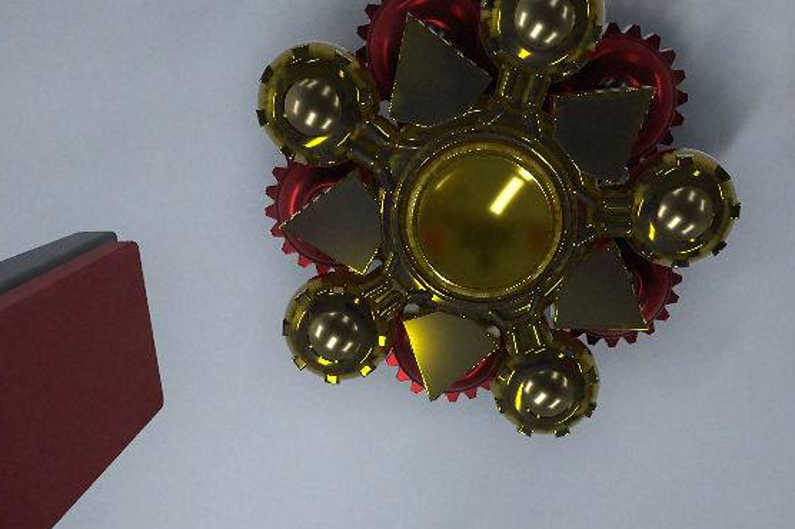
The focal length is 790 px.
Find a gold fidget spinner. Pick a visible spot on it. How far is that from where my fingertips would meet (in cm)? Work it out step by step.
Where the fingertips would meet: pixel (486, 288), depth ≈ 10.6 cm
Gold fidget spinner: pixel (509, 219), depth ≈ 11.9 cm
Forward = object depth − fingertip depth = 11.9 − 10.6 = 1.3 cm
Right of the fingertips ≈ 0.4 cm
Down from the fingertips ≈ -1.1 cm
Distance = √(forward² + right² + down²) = √(1.3² + 0.4² + (-1.1)²) = 1.7 cm
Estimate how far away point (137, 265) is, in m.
0.093
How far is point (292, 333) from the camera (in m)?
0.126
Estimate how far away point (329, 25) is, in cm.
13.6
